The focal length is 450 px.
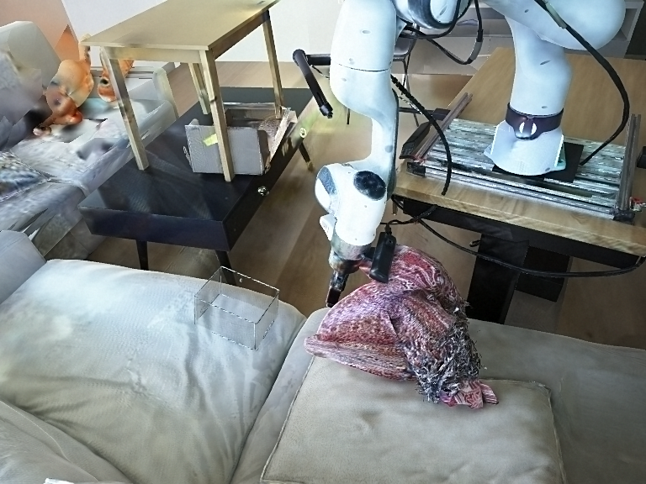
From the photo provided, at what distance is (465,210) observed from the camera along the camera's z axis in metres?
1.077

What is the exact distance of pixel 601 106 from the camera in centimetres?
139.8

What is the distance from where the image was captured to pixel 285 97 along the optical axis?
2.375 meters

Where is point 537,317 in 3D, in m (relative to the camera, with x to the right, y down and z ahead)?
(0.732, 0.257, 1.519)

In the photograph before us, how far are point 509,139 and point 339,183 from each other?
0.437 m

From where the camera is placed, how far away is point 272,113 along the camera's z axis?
210.0 cm

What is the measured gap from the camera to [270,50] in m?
1.898

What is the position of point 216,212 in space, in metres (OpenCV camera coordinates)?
(-0.380, -0.107, 1.592)

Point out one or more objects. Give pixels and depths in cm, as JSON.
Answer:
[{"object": "orange plush toy", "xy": [63, 99], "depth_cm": 226.0}, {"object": "red patterned blanket", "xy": [405, 331], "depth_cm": 92.1}, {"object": "cardboard box", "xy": [251, 159], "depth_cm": 171.8}, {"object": "clear box", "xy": [248, 316], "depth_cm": 115.0}]

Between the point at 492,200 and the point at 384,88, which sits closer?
the point at 384,88

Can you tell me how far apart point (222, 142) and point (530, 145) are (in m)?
1.071

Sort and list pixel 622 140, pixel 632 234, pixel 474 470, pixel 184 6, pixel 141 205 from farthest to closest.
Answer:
pixel 184 6 > pixel 141 205 > pixel 622 140 > pixel 632 234 > pixel 474 470

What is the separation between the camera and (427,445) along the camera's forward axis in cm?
84.2

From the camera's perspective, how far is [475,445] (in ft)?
2.685

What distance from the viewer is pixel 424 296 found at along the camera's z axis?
0.973 m

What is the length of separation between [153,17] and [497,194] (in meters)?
1.450

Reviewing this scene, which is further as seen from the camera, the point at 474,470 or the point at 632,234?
the point at 632,234

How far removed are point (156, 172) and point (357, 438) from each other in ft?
4.614
